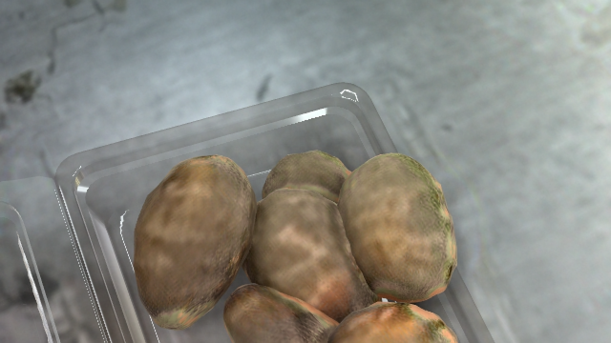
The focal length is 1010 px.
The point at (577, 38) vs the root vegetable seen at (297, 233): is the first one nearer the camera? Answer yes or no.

No

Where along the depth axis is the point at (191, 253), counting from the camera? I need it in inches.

Approx. 12.5 inches

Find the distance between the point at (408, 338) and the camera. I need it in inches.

Approx. 12.1 inches

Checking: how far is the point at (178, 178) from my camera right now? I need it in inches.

Approx. 12.9 inches

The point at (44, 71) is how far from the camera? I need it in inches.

Approx. 16.4 inches

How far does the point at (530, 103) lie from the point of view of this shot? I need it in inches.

Approx. 15.2 inches

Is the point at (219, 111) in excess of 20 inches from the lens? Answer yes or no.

No

